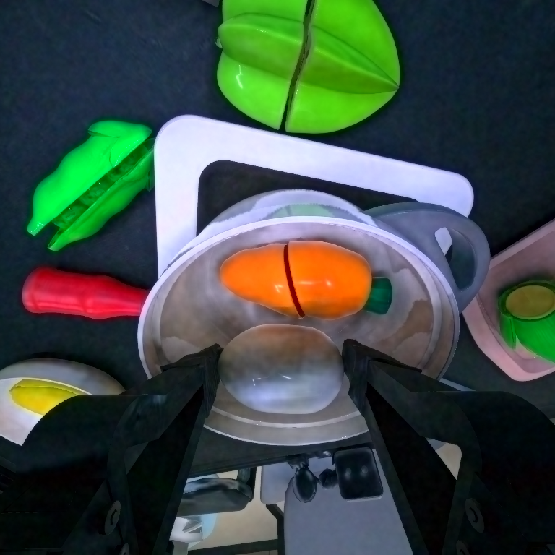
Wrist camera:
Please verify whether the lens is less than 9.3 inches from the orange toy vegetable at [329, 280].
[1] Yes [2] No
[1] Yes
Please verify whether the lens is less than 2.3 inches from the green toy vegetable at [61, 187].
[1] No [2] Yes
[1] No
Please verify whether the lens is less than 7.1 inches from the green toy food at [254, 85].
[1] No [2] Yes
[2] Yes
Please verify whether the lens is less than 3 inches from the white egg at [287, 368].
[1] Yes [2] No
[2] No
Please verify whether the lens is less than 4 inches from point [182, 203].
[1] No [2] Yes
[1] No
